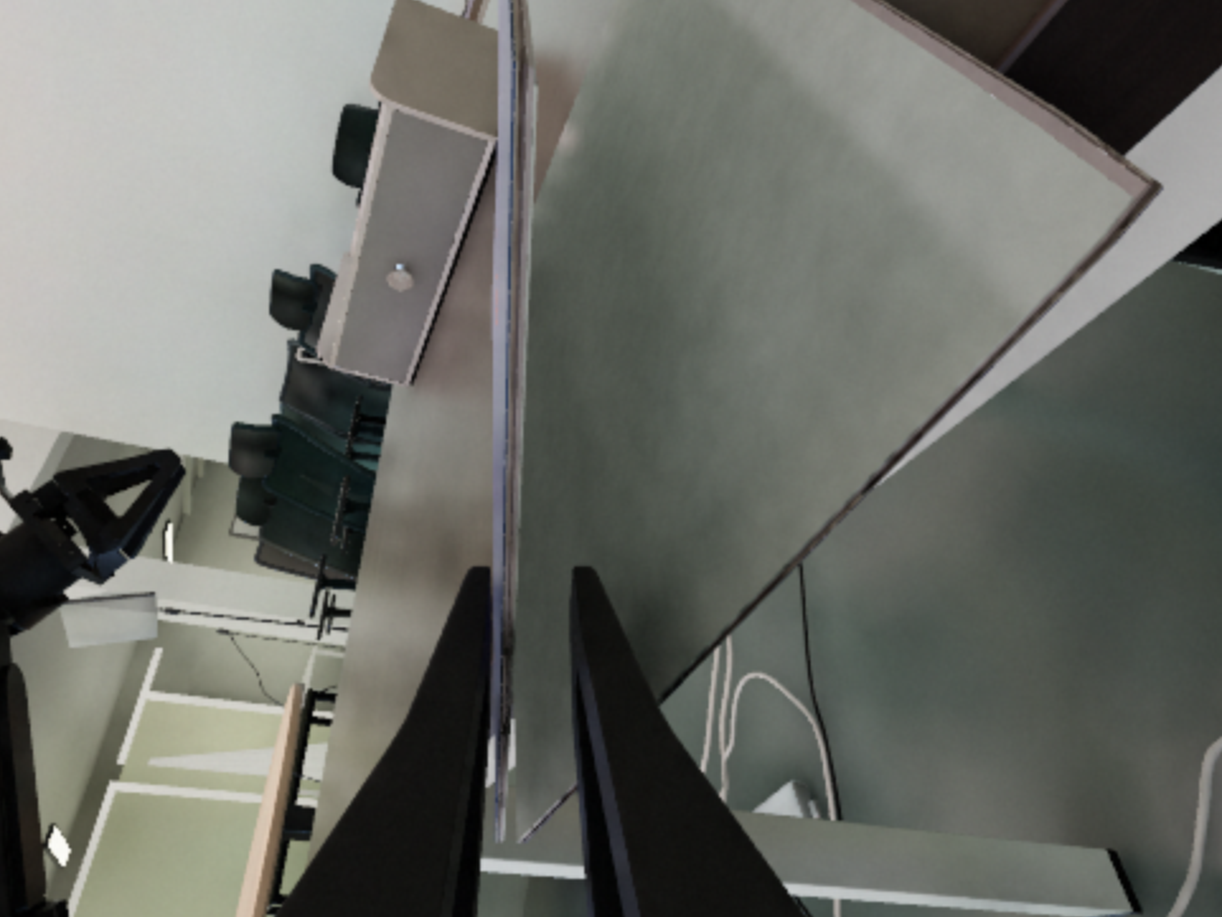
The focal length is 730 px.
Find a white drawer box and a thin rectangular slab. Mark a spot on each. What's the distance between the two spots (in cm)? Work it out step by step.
White drawer box: at (407, 217), depth ≈ 48.3 cm
Thin rectangular slab: at (765, 237), depth ≈ 11.0 cm
Difference across the image ≈ 15.5 cm
Depth difference = 48.3 − 11.0 = 37.3 cm
Total distance = √(difference across the image² + depth difference²) = √(15.5² + 37.3²) = 40.4 cm
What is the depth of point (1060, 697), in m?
0.78
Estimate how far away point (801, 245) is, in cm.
10.0
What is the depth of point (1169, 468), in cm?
73.0
